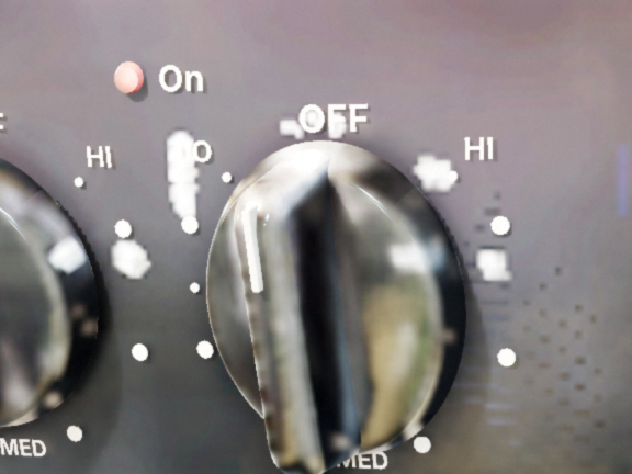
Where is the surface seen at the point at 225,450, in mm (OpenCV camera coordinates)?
(-17, 41, 537)

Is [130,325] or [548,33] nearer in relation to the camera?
[548,33]

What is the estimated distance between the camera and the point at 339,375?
19.95 inches

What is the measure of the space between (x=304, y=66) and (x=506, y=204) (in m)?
0.04

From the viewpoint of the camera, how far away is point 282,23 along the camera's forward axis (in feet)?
1.66

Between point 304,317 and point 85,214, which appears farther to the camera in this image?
point 85,214

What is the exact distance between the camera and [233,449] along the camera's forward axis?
0.54 metres

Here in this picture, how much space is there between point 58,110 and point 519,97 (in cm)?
9.2

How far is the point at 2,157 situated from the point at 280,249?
7.6 cm

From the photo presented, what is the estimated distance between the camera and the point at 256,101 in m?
0.51

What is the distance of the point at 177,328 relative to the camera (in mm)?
533

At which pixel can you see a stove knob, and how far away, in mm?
(20, 324), 533 mm

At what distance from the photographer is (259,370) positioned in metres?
0.49

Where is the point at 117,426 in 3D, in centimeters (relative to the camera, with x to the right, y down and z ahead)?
(-3.9, 3.7, 54.5)

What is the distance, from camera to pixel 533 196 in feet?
1.63

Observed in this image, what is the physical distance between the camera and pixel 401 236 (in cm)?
49.9

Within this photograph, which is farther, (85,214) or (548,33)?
(85,214)

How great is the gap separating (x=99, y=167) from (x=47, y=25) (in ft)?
0.09
